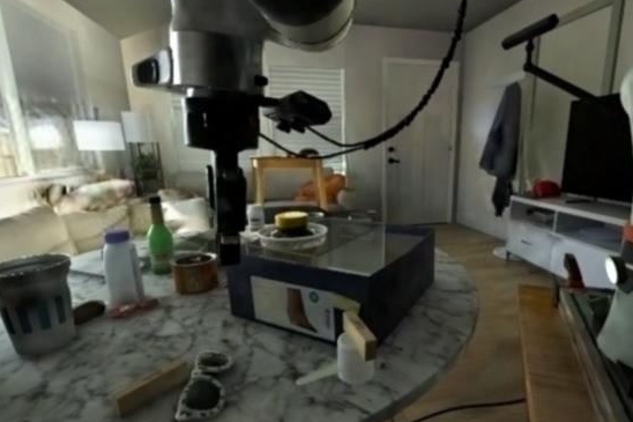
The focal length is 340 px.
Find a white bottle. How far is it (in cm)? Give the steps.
Pixel: (117, 263)
Endpoints: (116, 242), (129, 303)
Size in the image = √((129 − 116)² + (303 − 242)²) = 62 px
Real size ≈ 11.3 cm
Distance from the camera = focal length × real size / size in the image = 340 × 11.3 / 62 = 62.0 cm
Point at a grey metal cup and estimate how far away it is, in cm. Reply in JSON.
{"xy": [44, 308], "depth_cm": 46.5}
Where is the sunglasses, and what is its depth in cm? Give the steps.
Pixel: (203, 395)
Endpoints: (187, 384), (225, 394)
Size in the image = √((225 − 187)² + (394 − 384)²) = 39 px
Real size ≈ 4.3 cm
Distance from the camera = focal length × real size / size in the image = 340 × 4.3 / 39 = 37.5 cm
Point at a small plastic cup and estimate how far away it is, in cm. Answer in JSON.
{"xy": [362, 372], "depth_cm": 40.6}
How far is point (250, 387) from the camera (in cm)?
40.5
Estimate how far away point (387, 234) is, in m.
0.753
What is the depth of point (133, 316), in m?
0.582
